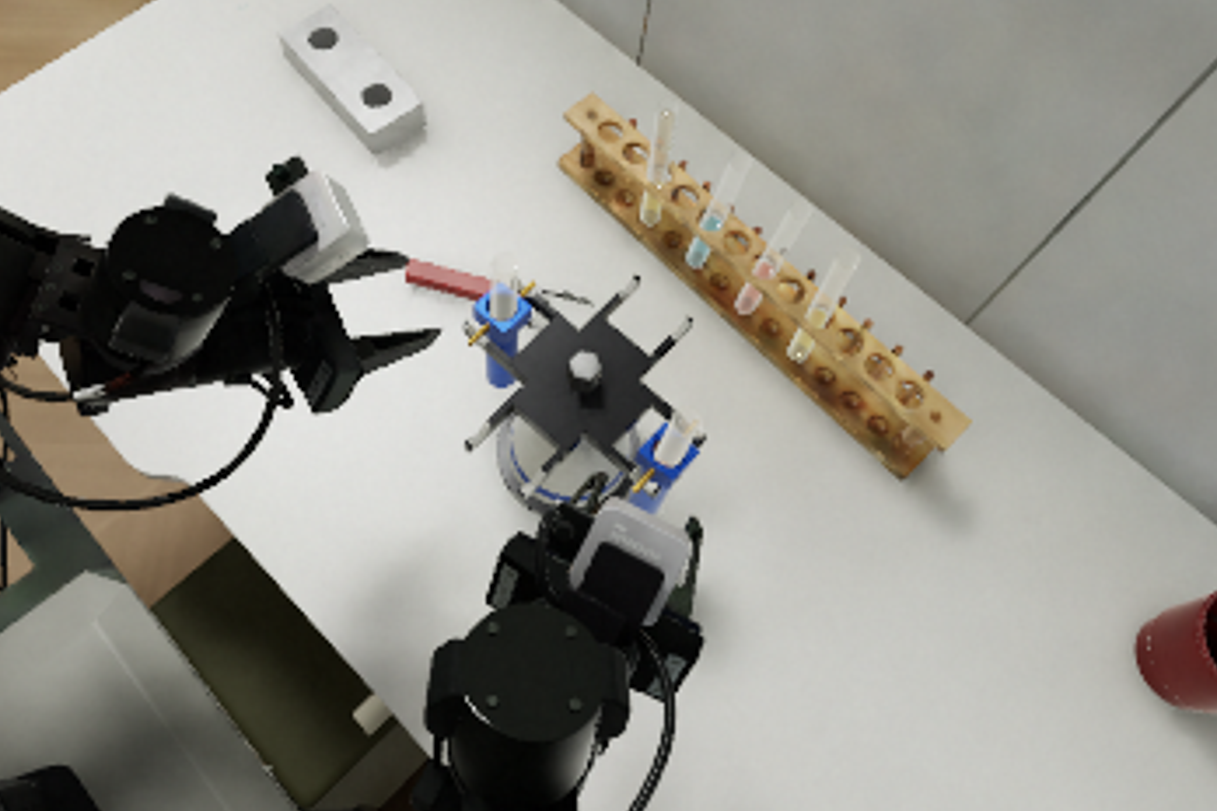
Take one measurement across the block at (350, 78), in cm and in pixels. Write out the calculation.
Real span: about 6.6 cm
Opposite edges: (325, 102), (377, 54)
Span in pixels = sqrt((377 - 325)^2 + (102 - 54)^2) = 71 px
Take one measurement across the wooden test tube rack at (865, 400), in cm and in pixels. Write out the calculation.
Real span: about 40.5 cm
Opposite edges: (569, 108), (943, 451)
Span in pixels = sqrt((943 - 569)^2 + (451 - 108)^2) = 507 px
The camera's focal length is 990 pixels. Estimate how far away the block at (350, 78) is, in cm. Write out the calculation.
Distance = focal length * real span / span in pixels = 990 * 6.6 / 71 = 92.0 cm
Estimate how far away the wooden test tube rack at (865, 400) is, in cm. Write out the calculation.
Distance = focal length * real span / span in pixels = 990 * 40.5 / 507 = 79.1 cm
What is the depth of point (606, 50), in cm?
98.8
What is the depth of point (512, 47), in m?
0.98
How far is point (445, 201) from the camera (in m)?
0.90
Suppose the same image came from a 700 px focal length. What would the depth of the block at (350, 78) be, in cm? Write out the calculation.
Distance = focal length * real span / span in pixels = 700 * 6.6 / 71 = 65.1 cm
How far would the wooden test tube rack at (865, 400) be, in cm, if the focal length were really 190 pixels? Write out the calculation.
Distance = focal length * real span / span in pixels = 190 * 40.5 / 507 = 15.2 cm
